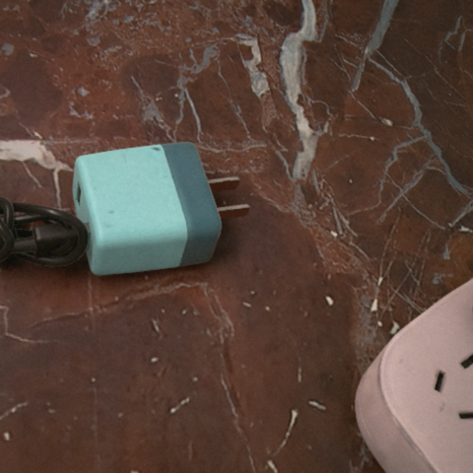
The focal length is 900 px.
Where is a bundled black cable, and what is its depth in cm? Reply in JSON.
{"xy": [6, 232], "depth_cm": 30.2}
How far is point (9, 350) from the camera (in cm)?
30.1
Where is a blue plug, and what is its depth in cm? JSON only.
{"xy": [143, 220], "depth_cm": 30.6}
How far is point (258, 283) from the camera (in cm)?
33.2
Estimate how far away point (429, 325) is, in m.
0.297
